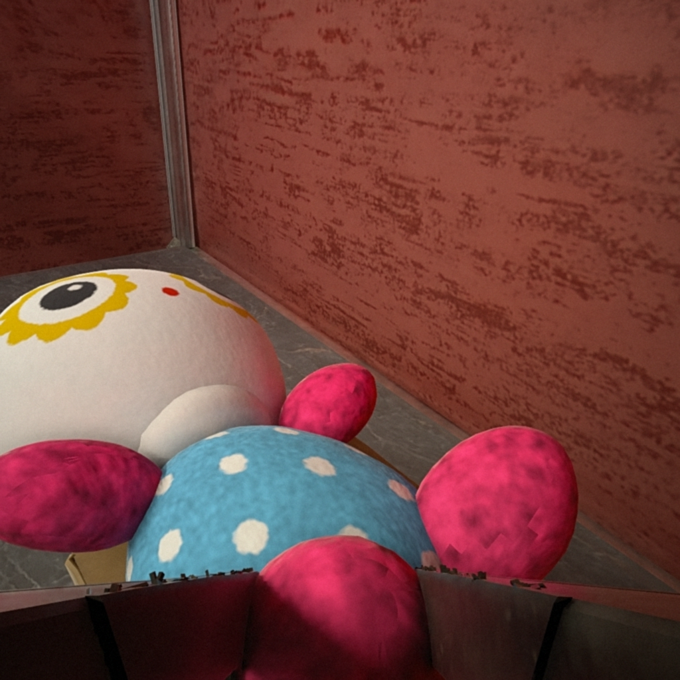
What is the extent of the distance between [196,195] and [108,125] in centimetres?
17.5

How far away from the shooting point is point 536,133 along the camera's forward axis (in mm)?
396

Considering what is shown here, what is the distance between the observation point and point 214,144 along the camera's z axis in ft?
2.76

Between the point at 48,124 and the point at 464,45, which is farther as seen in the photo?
the point at 48,124

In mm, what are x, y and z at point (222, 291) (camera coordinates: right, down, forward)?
(-177, -72, 791)

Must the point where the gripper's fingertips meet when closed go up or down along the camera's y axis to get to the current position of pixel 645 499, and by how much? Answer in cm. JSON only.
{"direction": "down", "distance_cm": 7.8}

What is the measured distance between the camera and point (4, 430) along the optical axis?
5.60 inches

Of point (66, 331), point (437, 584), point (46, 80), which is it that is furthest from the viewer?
point (46, 80)

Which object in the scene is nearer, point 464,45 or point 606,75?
point 606,75

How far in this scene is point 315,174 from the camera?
637 millimetres

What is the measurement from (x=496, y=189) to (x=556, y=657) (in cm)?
44.4

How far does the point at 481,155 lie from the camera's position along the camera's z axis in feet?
1.44

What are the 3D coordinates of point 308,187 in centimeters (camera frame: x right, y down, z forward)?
(-3.9, -19.0, 65.7)

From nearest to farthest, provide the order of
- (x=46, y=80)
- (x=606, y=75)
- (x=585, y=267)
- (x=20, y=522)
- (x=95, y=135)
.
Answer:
(x=20, y=522)
(x=606, y=75)
(x=585, y=267)
(x=46, y=80)
(x=95, y=135)

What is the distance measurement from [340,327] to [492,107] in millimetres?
341

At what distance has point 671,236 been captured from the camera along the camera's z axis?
0.34m

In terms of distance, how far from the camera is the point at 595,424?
0.43 meters

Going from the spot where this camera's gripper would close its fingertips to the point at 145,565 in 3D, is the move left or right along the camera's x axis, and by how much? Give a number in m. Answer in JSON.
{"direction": "left", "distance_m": 0.041}

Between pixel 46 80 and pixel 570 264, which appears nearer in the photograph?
pixel 570 264

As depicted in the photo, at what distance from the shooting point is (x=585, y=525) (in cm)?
45.1

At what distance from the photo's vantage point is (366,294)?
623mm

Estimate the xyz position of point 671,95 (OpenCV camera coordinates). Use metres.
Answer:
(0.201, -0.149, 0.321)

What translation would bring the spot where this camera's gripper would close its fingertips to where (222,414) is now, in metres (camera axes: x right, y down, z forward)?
(-0.033, -0.024, 0.064)

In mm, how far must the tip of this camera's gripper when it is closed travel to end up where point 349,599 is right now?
23

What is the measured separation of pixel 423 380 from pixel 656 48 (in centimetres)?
36.0

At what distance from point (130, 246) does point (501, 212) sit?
0.74m

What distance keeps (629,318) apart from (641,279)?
30mm
